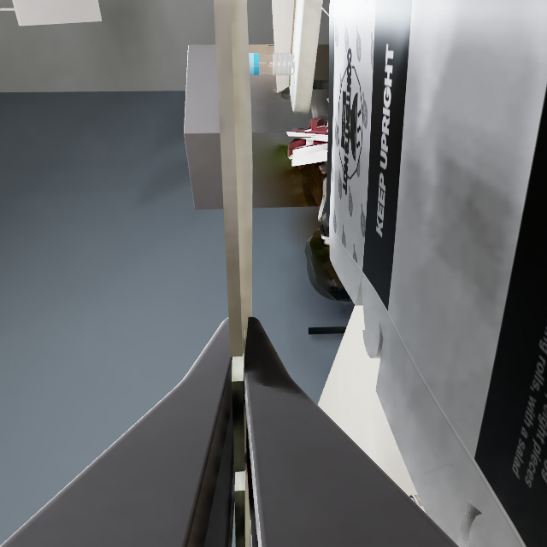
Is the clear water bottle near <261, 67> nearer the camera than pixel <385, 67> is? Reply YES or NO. NO.
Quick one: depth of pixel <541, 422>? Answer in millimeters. Looking through the camera, pixel <541, 422> is about 126 mm away.
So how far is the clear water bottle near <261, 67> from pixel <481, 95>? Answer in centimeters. The distance of the clear water bottle near <261, 67> from pixel <481, 95> is about 125.4 cm.
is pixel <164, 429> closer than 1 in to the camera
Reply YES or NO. NO.
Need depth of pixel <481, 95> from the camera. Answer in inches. The range from the camera to pixel <481, 95> is 5.8 in.
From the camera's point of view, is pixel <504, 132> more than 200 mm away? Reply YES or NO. NO.
